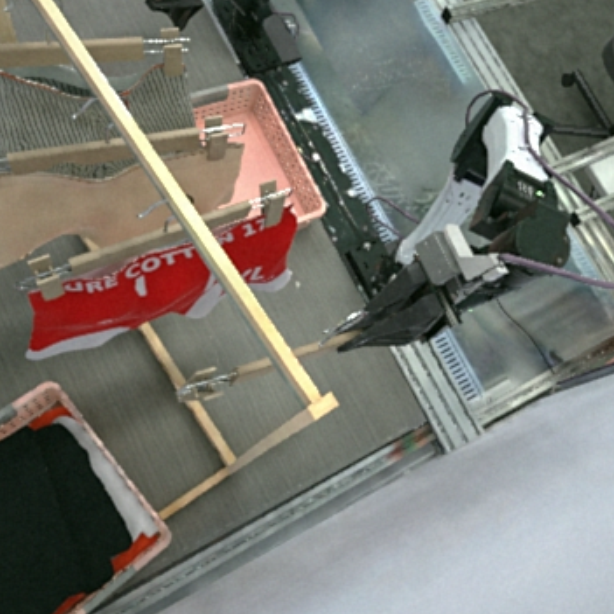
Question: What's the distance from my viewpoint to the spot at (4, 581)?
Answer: Maybe 85.7cm.

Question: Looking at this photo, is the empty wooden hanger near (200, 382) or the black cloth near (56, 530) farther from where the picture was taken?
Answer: Probably the black cloth.

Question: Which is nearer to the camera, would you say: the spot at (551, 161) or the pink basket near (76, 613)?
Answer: That's the pink basket near (76, 613).

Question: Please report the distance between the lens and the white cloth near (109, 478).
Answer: 95.5cm from the camera.

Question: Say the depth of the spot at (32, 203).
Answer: Roughly 72.7cm.

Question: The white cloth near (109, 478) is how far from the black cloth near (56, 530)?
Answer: Roughly 9.5cm.

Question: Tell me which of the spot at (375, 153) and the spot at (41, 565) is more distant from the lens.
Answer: It's the spot at (375, 153).

